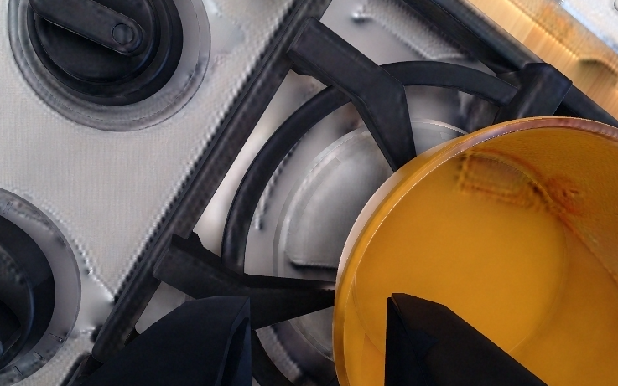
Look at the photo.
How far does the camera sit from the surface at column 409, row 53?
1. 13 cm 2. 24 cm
1

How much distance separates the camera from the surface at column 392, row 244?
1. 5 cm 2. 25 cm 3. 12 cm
3

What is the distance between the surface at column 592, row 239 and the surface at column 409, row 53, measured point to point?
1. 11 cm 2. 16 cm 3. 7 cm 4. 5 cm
3

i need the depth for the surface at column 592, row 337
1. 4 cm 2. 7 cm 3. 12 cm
3

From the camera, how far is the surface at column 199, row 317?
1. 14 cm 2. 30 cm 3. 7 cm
3

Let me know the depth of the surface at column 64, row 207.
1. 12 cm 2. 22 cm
1

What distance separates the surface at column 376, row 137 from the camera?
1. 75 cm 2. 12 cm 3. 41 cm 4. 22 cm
2

